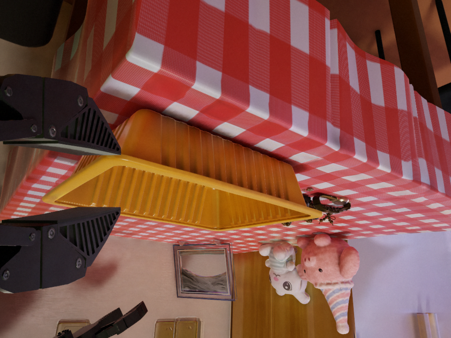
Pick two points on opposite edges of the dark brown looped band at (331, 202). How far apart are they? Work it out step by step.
Actual size ≈ 2.7 cm
Edges: (330, 213), (332, 195)
Apparent size = √((332 - 330)² + (213 - 195)²) = 18 px
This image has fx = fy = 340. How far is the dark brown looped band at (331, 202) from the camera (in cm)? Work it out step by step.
Distance from the camera = focal length × actual size / apparent size = 340 × 2.7 / 18 = 51.0 cm
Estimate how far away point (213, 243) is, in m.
1.02
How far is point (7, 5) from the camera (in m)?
0.71
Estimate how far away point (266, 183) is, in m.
0.35
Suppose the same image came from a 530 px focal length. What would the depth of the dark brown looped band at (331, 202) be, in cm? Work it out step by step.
Distance from the camera = focal length × actual size / apparent size = 530 × 2.7 / 18 = 79.5 cm
